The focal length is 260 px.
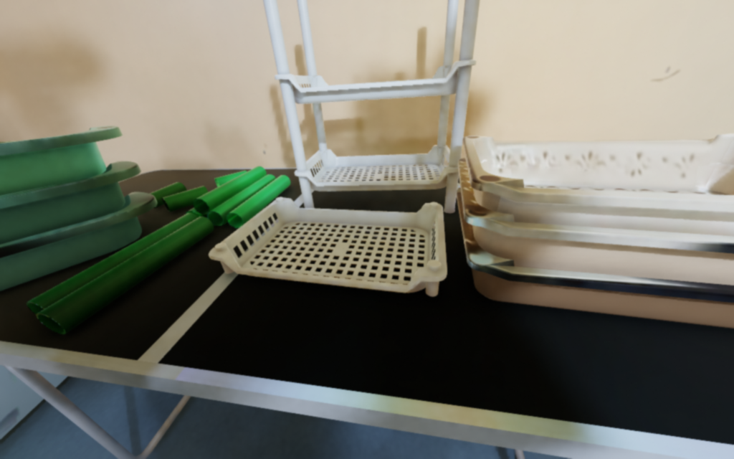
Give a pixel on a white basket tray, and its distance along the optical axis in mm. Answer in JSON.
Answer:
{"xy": [421, 217], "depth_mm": 393}

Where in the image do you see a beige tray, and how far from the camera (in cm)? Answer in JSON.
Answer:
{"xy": [577, 289], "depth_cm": 23.0}

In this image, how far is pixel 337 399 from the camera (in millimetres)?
192

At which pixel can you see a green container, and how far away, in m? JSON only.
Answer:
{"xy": [64, 246], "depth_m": 0.353}

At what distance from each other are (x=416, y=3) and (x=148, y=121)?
82.3 centimetres

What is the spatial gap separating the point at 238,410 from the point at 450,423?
0.998 meters

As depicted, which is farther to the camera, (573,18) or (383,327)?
(573,18)

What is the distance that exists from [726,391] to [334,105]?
2.413 ft

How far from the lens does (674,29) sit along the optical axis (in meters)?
0.491

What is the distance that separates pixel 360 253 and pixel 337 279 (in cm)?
8.1

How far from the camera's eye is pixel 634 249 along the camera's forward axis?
0.670 ft

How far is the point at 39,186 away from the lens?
0.324 meters

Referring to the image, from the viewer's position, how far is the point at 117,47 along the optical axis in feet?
2.261

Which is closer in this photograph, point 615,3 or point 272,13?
point 272,13

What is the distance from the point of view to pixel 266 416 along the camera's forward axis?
0.864 m

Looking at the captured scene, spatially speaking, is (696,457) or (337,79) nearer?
(696,457)

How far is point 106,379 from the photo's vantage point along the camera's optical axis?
23.7cm

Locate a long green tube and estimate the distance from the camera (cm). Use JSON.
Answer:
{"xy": [59, 319], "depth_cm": 25.1}

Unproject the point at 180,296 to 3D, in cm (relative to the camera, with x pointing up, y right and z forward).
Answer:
(-7.9, -21.9, 30.1)

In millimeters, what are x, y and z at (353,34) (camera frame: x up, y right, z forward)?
(443, -30, 584)

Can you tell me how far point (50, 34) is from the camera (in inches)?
27.65
